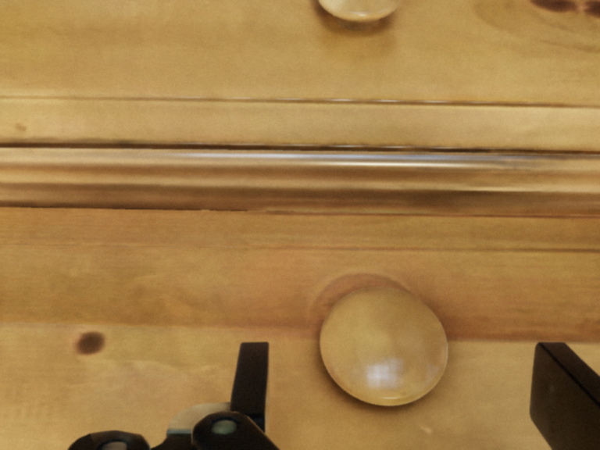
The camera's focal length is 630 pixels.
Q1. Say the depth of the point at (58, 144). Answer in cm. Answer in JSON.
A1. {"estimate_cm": 30.9}

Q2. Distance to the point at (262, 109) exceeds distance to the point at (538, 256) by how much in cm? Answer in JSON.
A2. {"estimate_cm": 4.9}

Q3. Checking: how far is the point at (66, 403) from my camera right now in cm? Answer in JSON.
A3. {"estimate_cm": 22.8}

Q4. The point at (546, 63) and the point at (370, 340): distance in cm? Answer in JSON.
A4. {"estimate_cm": 20.5}

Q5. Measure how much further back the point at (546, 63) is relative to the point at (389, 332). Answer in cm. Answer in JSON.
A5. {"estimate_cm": 11.7}

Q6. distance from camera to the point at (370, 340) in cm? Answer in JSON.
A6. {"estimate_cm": 21.9}

